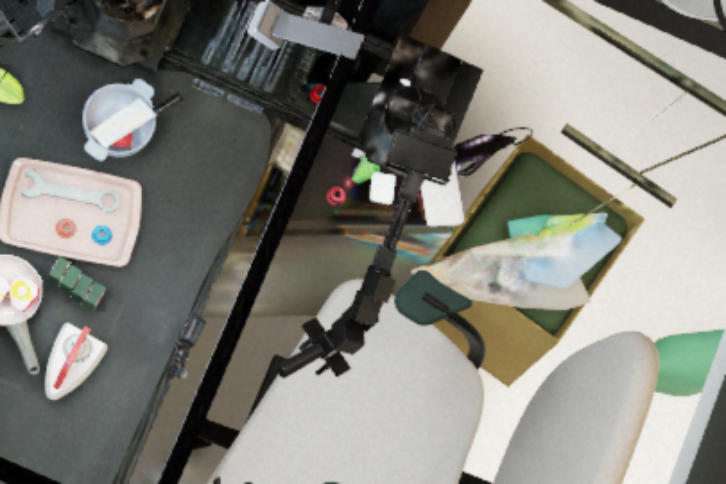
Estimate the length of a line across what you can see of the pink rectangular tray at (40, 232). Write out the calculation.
Actual size: about 22.7 cm
Edge pixels: (1, 198), (139, 225)
Apparent size = sqrt((139 - 1)^2 + (225 - 198)^2) = 141 px
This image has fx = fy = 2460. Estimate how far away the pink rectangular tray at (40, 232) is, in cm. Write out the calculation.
Distance from the camera = focal length * actual size / apparent size = 2460 * 22.7 / 141 = 396.0 cm
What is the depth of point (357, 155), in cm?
426.0
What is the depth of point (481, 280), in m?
4.466
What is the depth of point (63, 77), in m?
4.056
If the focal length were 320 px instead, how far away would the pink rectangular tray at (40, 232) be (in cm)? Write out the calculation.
Distance from the camera = focal length * actual size / apparent size = 320 * 22.7 / 141 = 51.5 cm
